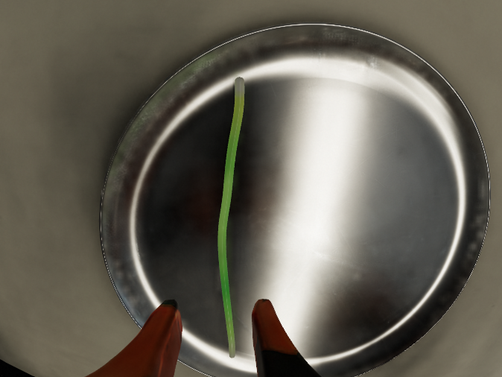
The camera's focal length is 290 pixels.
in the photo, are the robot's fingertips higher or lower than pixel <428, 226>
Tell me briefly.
In the photo, the robot's fingertips appear lower than pixel <428, 226>.
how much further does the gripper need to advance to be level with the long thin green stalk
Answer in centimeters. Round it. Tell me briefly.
About 4cm along the axis.
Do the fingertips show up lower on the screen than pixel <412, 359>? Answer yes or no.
No.
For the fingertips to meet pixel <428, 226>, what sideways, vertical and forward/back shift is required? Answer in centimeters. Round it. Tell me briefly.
14cm right, 2cm up and 4cm forward, relative to the hand.
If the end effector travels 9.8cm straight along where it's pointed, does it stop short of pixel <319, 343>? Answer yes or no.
No.
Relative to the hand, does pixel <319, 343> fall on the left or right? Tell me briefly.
Right, no doubt.
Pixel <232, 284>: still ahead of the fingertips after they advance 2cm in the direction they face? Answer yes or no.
Yes.
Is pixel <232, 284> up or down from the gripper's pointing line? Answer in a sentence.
In the end effector's frame, pointing straight at pixel <232, 284> requires the gripper to move down.
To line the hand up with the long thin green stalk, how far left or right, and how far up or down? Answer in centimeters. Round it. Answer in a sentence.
Jog 1cm right and 7cm up.
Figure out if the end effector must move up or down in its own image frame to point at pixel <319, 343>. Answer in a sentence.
Move down in the image.
